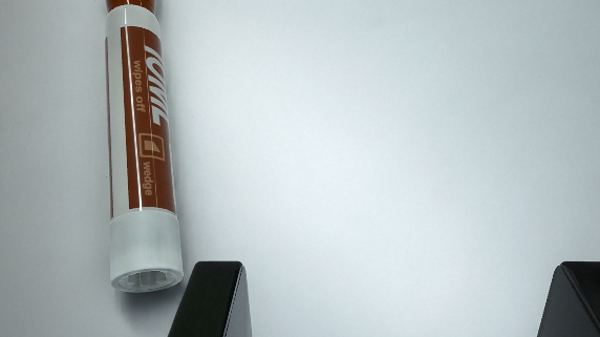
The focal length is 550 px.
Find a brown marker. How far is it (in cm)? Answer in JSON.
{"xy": [126, 57], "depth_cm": 16.8}
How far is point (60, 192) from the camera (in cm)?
16.8
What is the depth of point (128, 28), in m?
0.173
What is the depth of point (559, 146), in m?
0.176
